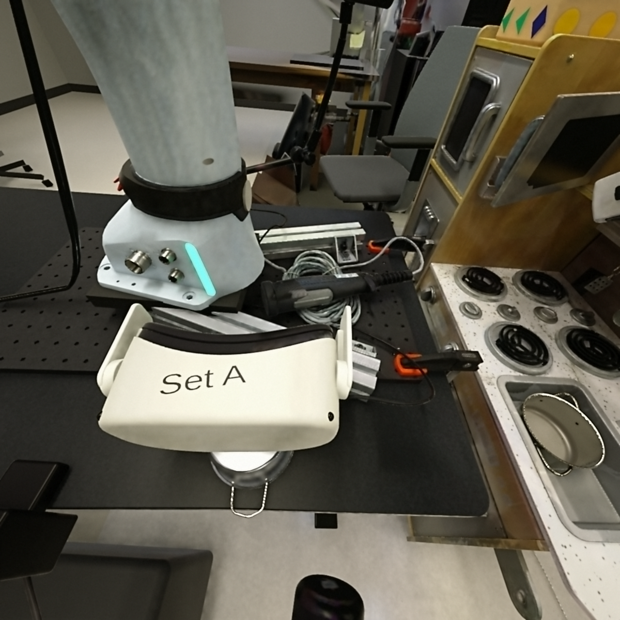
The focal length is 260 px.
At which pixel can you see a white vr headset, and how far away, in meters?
[303, 386], 0.180 meters

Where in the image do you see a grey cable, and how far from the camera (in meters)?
(323, 265), 0.461 meters

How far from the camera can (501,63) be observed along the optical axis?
20.59 inches

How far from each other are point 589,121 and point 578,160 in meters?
0.09

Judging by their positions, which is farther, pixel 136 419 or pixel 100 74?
pixel 100 74

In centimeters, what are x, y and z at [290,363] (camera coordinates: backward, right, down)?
(-18.7, -1.4, 3.8)

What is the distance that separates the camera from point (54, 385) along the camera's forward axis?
1.059ft

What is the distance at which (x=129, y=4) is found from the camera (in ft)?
0.50

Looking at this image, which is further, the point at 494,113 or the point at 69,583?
the point at 494,113

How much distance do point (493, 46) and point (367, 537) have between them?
1.28 m

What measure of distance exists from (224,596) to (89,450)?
28.91 inches

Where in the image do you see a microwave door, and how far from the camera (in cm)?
[582,119], 40.1 cm

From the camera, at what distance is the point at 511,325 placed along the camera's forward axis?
1.961 ft

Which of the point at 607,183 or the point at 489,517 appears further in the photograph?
the point at 489,517

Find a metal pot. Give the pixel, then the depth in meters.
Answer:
(273, 463), 0.243 meters

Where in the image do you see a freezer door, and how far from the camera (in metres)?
(469, 122), 0.616 metres

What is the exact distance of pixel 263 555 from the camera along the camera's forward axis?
0.75m

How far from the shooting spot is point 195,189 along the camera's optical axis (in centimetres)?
25.5

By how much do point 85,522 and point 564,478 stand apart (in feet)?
3.95

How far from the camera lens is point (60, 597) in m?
0.42

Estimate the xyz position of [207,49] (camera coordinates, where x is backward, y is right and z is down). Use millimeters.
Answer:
(-194, -76, -193)

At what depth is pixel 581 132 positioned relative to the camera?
423mm
